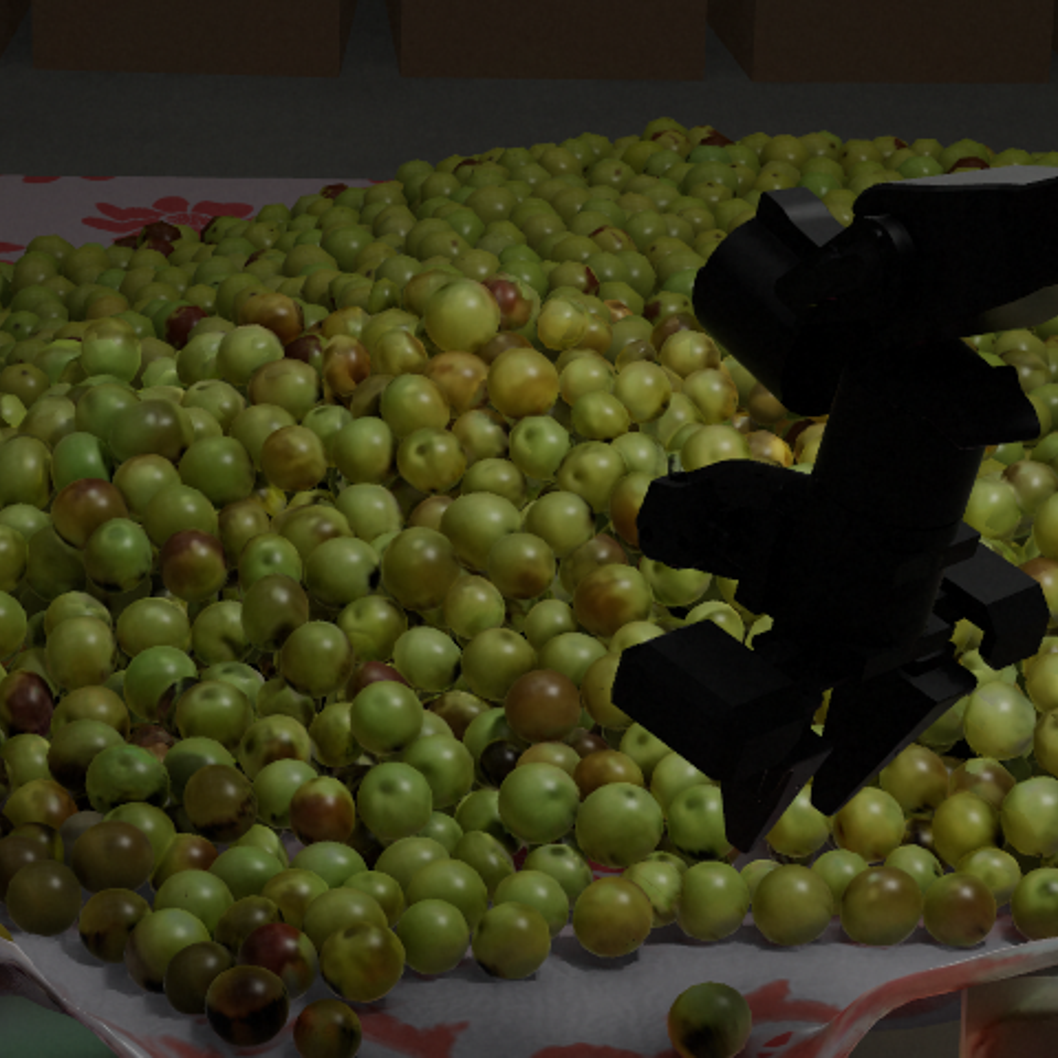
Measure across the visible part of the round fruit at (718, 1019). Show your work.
True size: about 3.2 cm
Edge pixels: (667, 1019), (751, 1019)
Apparent size = 751 - 667 = 84 px
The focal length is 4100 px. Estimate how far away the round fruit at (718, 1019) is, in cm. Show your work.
Depth = focal length * true size / apparent size = 4100 * 3.2 / 84 = 156.2 cm
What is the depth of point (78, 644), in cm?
181.7
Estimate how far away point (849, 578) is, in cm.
146.5
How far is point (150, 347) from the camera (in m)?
2.104
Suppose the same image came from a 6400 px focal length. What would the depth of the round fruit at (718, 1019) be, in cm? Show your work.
Depth = focal length * true size / apparent size = 6400 * 3.2 / 84 = 243.8 cm
